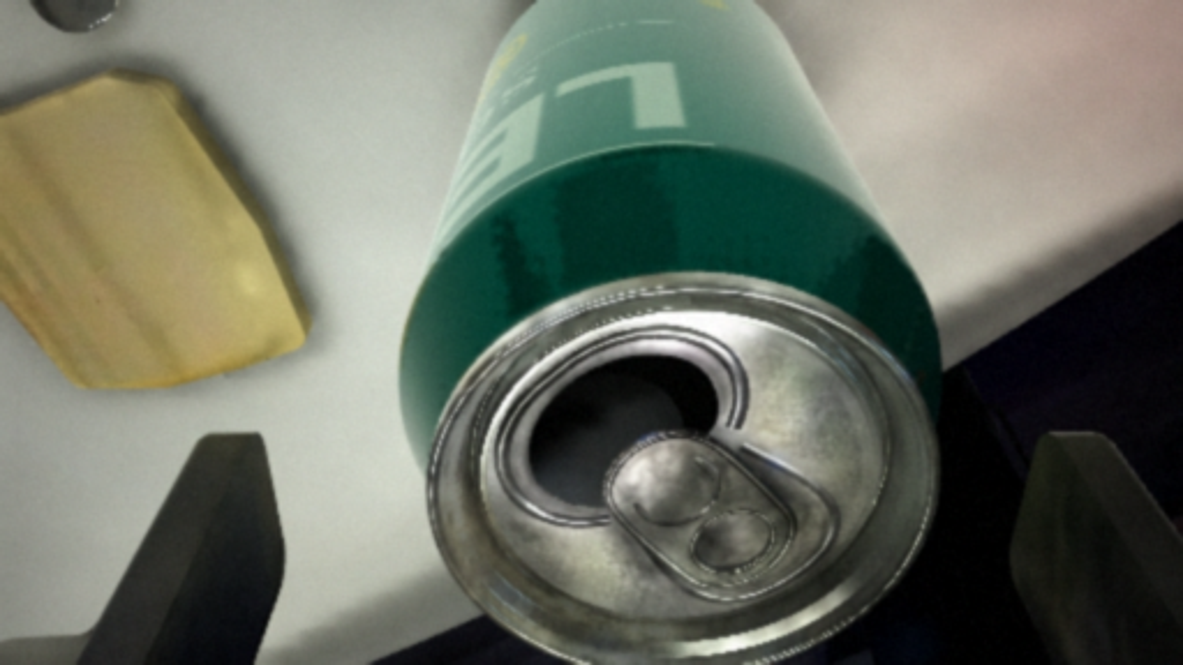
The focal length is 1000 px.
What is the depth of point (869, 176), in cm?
21.7
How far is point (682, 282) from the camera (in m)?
0.092
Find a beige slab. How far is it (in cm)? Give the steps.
Location: (95, 213)
Endpoints: (72, 83), (183, 383)
Size in the image = sqrt((183 - 72)^2 + (383 - 83)^2) = 320 px
True size ≈ 7.1 cm
Distance = focal length * true size / size in the image = 1000 * 7.1 / 320 = 22.2 cm
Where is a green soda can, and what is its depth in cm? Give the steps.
Location: (728, 428)
Endpoints: (402, 332), (937, 332)
Size in the image = 937 - 402 = 535 px
True size ≈ 5.9 cm
Distance = focal length * true size / size in the image = 1000 * 5.9 / 535 = 11.0 cm
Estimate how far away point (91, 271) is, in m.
0.220
